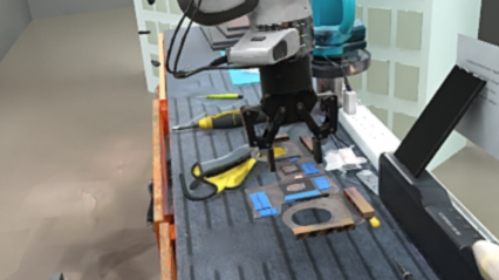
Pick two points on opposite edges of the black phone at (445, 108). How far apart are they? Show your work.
Real span ≈ 16.2 cm
Edge pixels: (404, 167), (471, 72)
Apparent span = √((471 − 404)² + (167 − 72)²) = 116 px
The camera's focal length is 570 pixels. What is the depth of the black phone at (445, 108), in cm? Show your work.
Distance = focal length × real span / apparent span = 570 × 16.2 / 116 = 79.6 cm
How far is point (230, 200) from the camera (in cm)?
101.9
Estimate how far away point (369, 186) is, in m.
1.004
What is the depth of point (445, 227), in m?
0.743
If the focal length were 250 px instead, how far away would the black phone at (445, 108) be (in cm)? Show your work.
Distance = focal length × real span / apparent span = 250 × 16.2 / 116 = 34.9 cm
